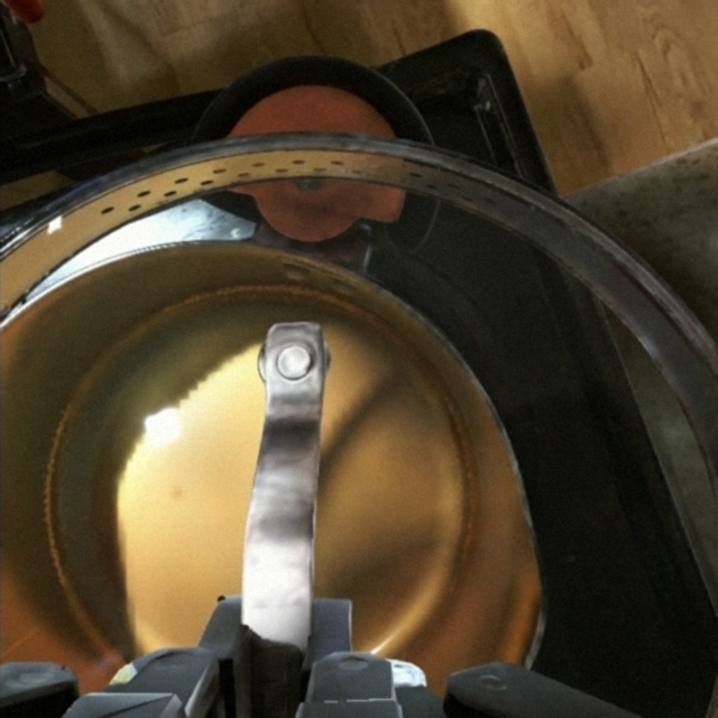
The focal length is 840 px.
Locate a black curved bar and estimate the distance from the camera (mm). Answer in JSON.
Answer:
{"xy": [22, 160], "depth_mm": 505}

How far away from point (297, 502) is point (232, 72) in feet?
4.250

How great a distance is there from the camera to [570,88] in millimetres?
1333

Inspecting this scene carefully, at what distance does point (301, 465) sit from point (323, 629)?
0.100 ft

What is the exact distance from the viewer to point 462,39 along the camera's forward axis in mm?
428

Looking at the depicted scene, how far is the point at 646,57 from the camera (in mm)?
1331

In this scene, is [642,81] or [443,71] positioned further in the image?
[642,81]

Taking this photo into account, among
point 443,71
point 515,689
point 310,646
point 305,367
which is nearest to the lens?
point 515,689

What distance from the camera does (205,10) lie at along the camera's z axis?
1.338m

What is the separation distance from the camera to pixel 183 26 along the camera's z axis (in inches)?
52.69

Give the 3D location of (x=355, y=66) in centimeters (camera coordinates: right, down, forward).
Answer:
(-0.1, -9.6, 27.8)

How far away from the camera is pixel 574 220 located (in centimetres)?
19.2

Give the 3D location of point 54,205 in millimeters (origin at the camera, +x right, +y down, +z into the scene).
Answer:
(-70, -35, 193)

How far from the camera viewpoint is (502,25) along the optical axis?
1333 millimetres

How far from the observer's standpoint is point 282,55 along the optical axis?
1.337 meters

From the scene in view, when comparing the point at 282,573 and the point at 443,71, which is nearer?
the point at 282,573

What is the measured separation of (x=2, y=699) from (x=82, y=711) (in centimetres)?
2.2

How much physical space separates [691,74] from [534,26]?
0.851ft
